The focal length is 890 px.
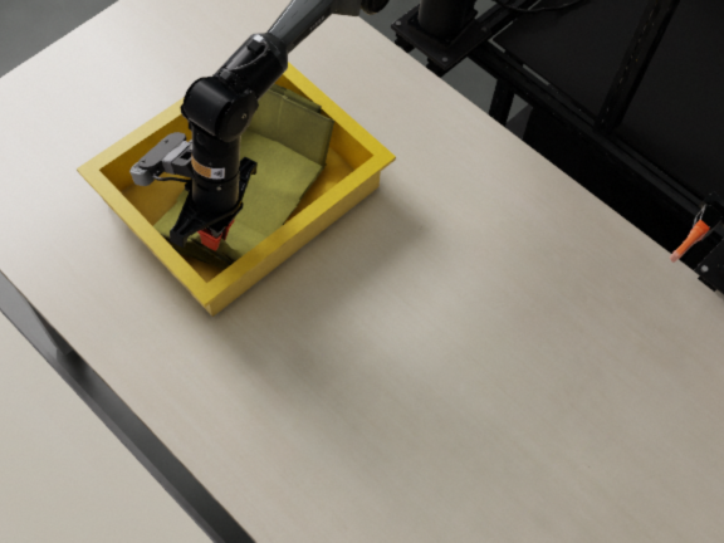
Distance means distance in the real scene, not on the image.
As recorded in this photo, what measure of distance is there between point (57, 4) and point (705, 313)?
1963 millimetres

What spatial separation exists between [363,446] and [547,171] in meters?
0.51

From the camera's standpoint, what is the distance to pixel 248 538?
71.49 inches

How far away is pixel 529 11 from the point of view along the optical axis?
149.5 cm

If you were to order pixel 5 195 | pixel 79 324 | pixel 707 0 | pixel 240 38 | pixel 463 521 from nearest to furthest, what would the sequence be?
1. pixel 463 521
2. pixel 79 324
3. pixel 5 195
4. pixel 240 38
5. pixel 707 0

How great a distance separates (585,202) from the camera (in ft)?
4.37

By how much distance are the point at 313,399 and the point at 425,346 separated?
16.9 cm

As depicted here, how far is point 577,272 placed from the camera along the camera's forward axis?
50.25 inches

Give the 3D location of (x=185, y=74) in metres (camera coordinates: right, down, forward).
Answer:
(-0.281, -0.313, 1.415)

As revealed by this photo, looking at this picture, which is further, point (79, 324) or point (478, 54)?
point (478, 54)

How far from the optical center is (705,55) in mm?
1492

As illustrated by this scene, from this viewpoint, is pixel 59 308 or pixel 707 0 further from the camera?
pixel 707 0

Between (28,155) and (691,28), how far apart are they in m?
1.10

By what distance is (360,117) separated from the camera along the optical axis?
1.39 meters

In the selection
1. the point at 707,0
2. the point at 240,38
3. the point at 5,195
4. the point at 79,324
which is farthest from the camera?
the point at 707,0

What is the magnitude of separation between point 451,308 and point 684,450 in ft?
1.16

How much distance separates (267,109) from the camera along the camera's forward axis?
132.0cm

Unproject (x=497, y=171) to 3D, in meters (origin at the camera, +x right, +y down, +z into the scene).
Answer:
(0.205, -0.151, 1.351)

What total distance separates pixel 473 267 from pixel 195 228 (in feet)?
1.34

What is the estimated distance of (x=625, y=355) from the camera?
48.00 inches

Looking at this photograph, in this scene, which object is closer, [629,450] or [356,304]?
[629,450]

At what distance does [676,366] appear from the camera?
1214 millimetres

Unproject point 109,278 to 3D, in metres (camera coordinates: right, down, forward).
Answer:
(-0.352, 0.010, 1.243)
